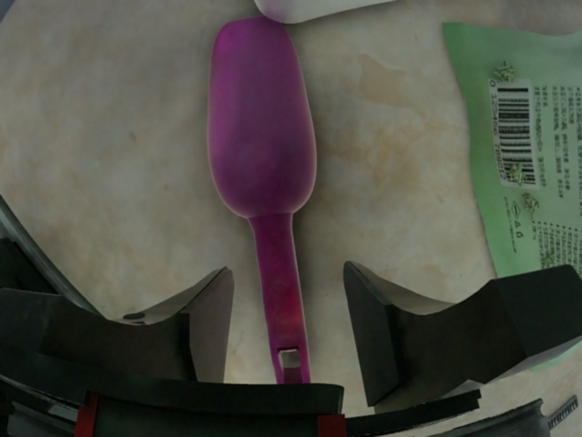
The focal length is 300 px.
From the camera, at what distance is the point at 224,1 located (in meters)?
0.156

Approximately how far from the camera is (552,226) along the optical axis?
13.4cm

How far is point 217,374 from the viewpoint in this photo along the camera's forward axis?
10.8cm

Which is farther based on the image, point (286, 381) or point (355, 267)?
point (286, 381)

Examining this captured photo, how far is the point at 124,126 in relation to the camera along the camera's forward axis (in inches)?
6.57

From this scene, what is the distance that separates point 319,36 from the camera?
0.161 m

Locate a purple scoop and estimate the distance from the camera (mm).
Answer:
(259, 166), 127 mm

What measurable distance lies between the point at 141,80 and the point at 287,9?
0.102 m

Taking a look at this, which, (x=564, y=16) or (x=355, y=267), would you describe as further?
(x=564, y=16)

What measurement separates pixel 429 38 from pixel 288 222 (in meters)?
0.153

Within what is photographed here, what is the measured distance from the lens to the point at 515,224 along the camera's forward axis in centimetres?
15.7

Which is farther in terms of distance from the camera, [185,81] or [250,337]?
[250,337]

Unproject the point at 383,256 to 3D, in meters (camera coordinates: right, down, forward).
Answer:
(0.057, 0.024, 0.179)

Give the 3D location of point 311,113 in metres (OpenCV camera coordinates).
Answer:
(0.012, -0.061, 0.167)

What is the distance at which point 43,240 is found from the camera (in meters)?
0.177

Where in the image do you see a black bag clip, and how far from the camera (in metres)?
[563,412], 0.201 metres

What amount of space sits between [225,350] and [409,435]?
20.3 centimetres

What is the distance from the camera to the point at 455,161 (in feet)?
0.562

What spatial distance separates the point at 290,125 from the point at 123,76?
127 mm
